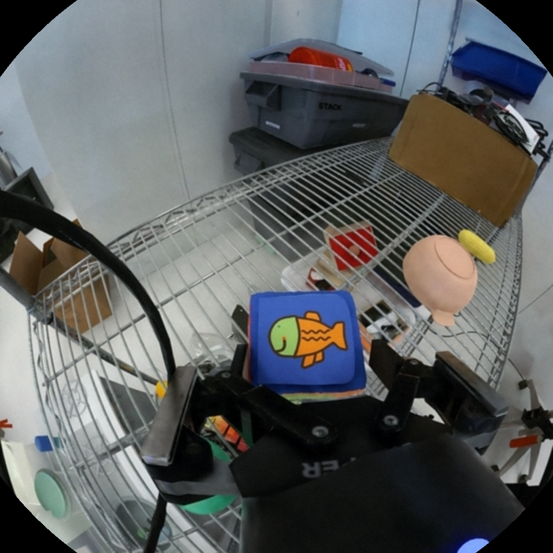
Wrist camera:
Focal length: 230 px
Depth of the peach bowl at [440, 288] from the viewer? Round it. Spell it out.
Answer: Twenty-four centimetres
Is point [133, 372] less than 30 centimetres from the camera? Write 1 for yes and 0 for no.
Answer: 0
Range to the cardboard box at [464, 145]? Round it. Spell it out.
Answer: Thirty-seven centimetres
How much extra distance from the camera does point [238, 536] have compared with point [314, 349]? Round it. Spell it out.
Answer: Twelve centimetres
